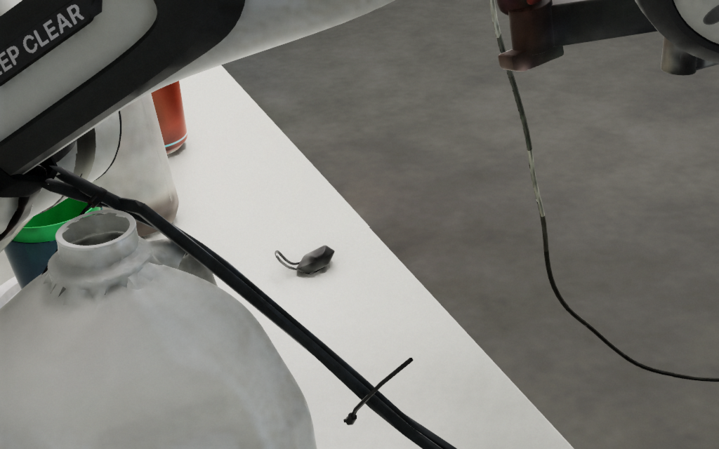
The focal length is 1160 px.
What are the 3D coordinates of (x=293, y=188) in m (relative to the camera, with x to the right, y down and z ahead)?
(-0.062, -0.034, 1.072)

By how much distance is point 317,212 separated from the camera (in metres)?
1.02

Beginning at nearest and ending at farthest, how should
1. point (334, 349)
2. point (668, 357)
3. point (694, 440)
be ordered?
point (334, 349), point (694, 440), point (668, 357)

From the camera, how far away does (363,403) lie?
1.835ft

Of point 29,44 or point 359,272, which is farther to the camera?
point 359,272

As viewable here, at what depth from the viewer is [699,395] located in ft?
7.12

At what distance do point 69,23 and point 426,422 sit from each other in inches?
14.94

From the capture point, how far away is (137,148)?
979mm

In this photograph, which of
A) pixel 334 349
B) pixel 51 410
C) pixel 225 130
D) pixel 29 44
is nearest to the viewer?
pixel 51 410

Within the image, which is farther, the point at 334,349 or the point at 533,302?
the point at 533,302

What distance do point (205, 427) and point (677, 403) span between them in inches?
72.00

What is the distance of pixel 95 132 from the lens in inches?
24.57

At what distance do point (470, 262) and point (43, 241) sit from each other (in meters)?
1.91

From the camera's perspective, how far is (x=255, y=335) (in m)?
0.49

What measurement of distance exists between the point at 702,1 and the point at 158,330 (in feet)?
0.81

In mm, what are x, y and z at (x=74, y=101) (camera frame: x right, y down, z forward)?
(-121, -52, 491)

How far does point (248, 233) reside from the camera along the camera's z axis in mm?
1000

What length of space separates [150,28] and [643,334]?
2020mm

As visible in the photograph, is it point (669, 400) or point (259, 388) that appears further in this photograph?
point (669, 400)

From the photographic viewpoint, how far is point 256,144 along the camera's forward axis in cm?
116.7

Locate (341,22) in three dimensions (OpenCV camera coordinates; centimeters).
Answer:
(-0.8, -9.1, 52.3)

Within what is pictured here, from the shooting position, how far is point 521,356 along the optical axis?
7.628 feet

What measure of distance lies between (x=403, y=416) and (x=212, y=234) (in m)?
0.47
